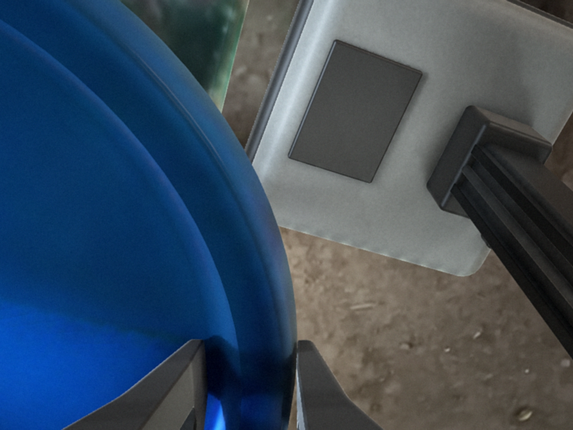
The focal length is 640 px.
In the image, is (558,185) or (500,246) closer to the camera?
(500,246)

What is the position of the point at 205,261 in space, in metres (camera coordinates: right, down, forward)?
(-0.016, 0.009, 0.125)

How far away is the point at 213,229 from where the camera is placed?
0.114 meters

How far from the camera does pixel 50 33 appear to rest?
102 millimetres

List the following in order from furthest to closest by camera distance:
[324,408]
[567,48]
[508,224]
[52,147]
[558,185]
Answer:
[567,48]
[558,185]
[508,224]
[52,147]
[324,408]

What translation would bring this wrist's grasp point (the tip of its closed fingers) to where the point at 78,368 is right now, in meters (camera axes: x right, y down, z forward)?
(-0.038, 0.001, 0.002)

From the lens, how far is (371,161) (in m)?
1.032

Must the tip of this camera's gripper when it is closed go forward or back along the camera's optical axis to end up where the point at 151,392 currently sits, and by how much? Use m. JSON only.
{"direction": "back", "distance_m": 0.034}

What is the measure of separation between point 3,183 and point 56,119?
0.017 metres

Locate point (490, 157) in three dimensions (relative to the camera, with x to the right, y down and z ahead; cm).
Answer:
(29.2, -8.2, 90.6)

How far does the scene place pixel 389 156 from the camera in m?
1.039

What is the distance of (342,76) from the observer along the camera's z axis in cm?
95.9

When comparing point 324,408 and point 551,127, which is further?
point 551,127

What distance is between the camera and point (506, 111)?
1021mm

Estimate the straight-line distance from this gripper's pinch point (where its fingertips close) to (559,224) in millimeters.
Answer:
688

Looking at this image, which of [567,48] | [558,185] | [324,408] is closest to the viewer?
[324,408]

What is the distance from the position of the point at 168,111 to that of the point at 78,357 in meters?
0.062

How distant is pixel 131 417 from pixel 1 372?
0.061 metres

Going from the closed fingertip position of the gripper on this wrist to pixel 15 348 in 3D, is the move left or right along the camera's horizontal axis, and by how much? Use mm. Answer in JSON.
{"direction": "left", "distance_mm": 50}

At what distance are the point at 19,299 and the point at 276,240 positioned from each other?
0.181 ft

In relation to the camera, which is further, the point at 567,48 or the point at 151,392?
the point at 567,48

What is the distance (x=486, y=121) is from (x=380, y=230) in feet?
0.882

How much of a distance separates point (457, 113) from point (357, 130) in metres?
0.164

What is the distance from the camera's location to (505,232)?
839 mm

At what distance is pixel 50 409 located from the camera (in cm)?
14.3

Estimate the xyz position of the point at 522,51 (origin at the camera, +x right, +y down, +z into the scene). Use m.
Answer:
(0.364, -0.253, 0.975)

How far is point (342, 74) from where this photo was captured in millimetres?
957
